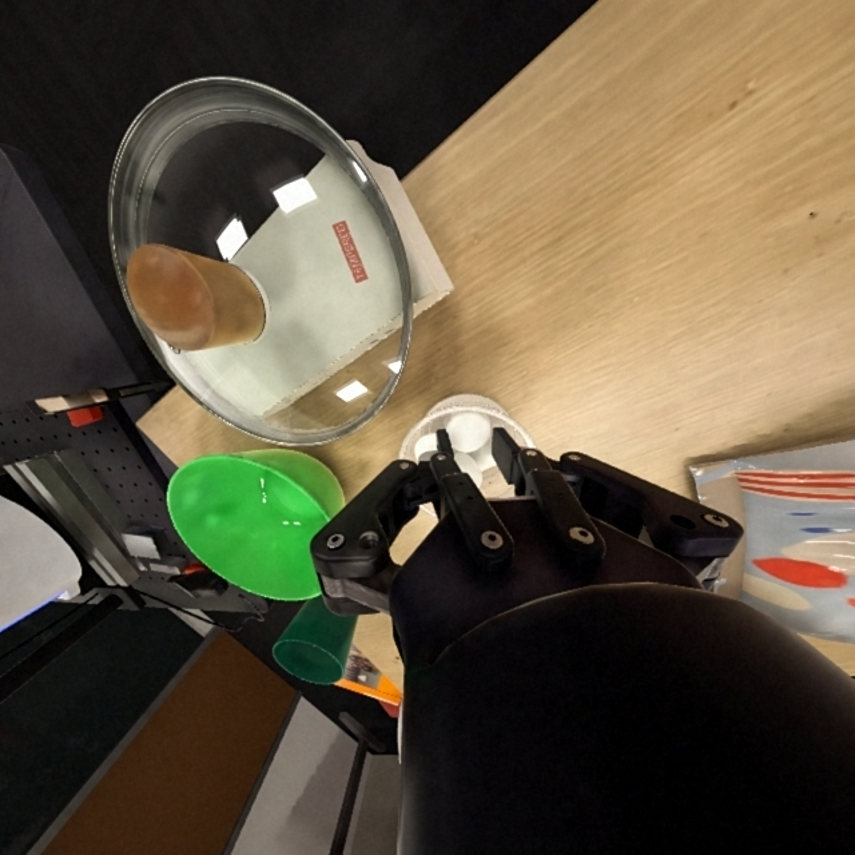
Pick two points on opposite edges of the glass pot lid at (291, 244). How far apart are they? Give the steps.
Real size ≈ 11.3 cm
Opposite edges: (135, 323), (384, 198)
Size in the image = √((384 − 135)² + (323 − 198)²) = 279 px
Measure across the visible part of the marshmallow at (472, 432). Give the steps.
Real size ≈ 2.6 cm
Opposite edges: (448, 432), (491, 432)
Size in the image = 491 − 448 = 43 px
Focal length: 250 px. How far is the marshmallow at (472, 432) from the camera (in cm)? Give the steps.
Depth = focal length × real size ÷ size in the image = 250 × 2.6 ÷ 43 = 15.1 cm
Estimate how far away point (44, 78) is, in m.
0.777
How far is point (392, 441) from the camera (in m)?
0.234
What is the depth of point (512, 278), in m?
0.171
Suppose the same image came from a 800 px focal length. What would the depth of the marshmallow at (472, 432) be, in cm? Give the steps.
Depth = focal length × real size ÷ size in the image = 800 × 2.6 ÷ 43 = 48.4 cm
